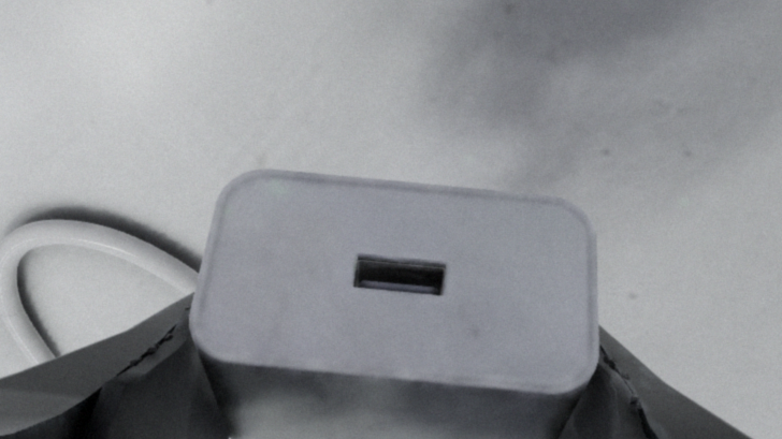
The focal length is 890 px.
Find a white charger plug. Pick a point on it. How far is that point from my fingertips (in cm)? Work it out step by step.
Where the fingertips would meet: pixel (401, 290), depth ≈ 14.7 cm
White charger plug: pixel (489, 354), depth ≈ 11.7 cm
Ahead = object depth − fingertip depth = 11.7 − 14.7 = -3.0 cm
Right of the fingertips ≈ 1.2 cm
Down from the fingertips ≈ 0.9 cm
Total distance = √(ahead² + right² + down²) = √((-3.0)² + 1.2² + 0.9²) = 3.4 cm
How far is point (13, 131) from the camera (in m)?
0.233
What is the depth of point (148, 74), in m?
0.216
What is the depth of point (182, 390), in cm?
11.7
